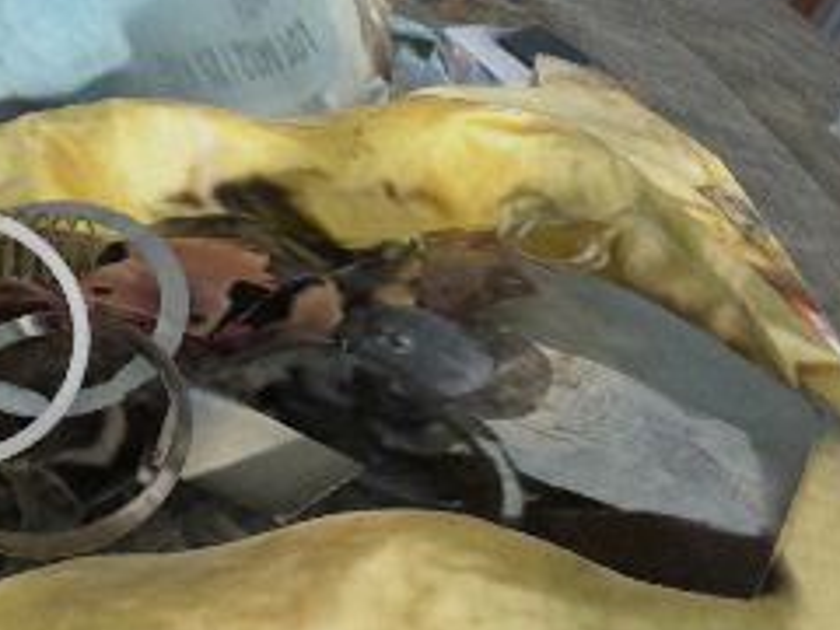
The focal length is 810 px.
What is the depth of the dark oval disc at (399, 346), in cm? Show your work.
Physical span ≈ 5.8 cm
Endpoints: (339, 321), (489, 384)
Apparent span = √((489 - 339)² + (384 - 321)²) = 163 px
Distance = focal length · physical span / apparent span = 810 · 5.8 / 163 = 28.8 cm
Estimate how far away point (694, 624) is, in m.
0.199
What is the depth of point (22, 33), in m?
0.293
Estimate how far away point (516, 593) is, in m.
0.155
